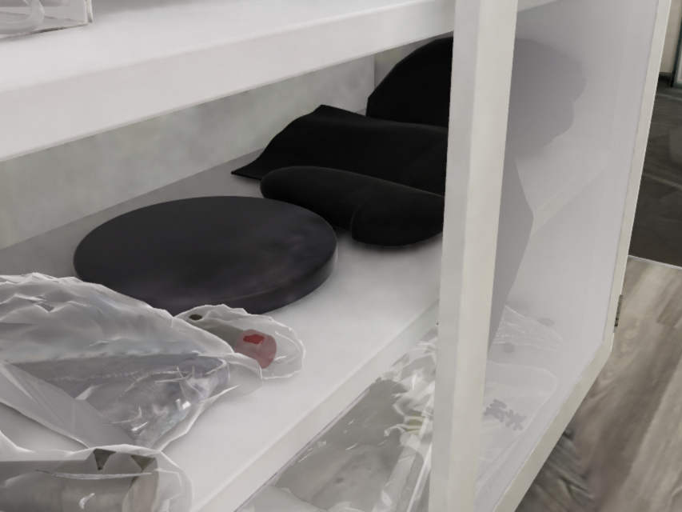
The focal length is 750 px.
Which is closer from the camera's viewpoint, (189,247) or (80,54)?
(80,54)

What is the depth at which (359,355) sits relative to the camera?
0.56 meters

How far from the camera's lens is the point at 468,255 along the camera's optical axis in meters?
0.56

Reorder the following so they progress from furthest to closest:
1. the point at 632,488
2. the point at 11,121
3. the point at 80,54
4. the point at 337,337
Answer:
the point at 632,488 → the point at 337,337 → the point at 80,54 → the point at 11,121

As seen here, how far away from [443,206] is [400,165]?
0.460 ft

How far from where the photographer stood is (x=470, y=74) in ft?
1.63

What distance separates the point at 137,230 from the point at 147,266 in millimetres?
81

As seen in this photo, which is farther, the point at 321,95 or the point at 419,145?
the point at 321,95

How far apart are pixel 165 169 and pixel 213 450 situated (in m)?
0.50

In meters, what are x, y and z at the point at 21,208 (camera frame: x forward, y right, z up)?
(0.746, -0.314, 0.047)

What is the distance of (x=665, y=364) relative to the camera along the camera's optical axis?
4.425ft

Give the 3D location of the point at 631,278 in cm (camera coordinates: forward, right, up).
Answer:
(165.8, 65.0, -5.1)

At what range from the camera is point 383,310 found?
618 mm

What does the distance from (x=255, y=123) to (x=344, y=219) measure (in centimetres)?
32.3

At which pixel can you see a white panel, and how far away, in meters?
(544, 74), 0.611 meters

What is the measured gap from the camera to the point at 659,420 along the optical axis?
1.20 metres

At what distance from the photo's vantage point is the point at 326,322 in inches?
23.68

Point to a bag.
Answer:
[31,350]

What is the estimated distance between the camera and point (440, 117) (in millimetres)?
985
